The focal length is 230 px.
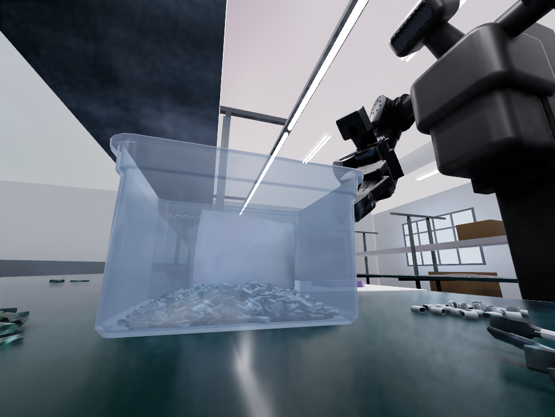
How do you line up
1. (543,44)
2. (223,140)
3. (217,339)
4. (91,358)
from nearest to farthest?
(91,358), (217,339), (543,44), (223,140)

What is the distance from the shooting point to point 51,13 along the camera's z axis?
1.016 ft

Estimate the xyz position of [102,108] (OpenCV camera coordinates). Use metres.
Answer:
(-0.379, -0.215, 0.493)

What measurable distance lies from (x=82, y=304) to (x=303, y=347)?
275 millimetres

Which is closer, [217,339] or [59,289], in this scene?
[217,339]

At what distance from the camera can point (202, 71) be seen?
1.305 ft

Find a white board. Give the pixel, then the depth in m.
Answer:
[398, 290], 0.500 m

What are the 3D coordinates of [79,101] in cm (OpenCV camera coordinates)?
(-41.0, -22.1, 47.3)

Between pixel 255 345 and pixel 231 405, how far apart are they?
0.057 m

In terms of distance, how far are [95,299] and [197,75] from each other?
1.259ft

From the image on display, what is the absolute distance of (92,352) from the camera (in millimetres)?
112

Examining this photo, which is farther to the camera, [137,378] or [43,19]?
[43,19]

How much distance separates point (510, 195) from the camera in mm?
605

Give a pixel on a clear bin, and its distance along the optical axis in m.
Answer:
[168, 239], 0.148 m

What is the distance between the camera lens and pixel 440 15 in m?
0.563

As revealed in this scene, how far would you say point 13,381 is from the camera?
0.082m

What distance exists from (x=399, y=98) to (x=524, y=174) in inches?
16.20

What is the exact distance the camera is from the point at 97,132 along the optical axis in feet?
1.897

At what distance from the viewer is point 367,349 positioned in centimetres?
12.1
